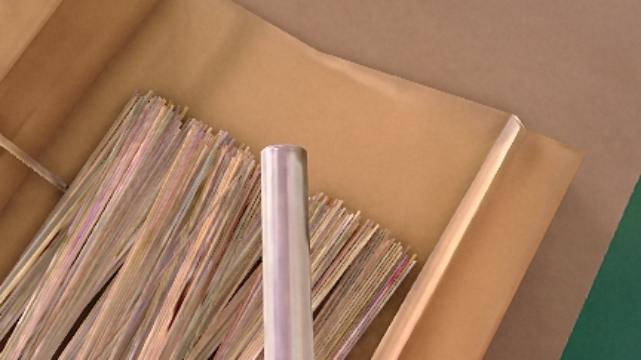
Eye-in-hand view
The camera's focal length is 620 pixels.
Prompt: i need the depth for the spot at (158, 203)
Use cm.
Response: Around 29.8 cm.

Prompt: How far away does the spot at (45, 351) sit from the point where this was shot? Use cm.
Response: Estimated at 28.7 cm.

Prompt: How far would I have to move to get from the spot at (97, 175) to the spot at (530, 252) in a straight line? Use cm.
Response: Straight line: 21.3 cm.

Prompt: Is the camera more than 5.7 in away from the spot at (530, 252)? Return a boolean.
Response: true

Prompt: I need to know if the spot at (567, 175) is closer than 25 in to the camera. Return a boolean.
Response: true

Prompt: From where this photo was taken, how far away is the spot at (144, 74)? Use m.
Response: 0.348 m or so.

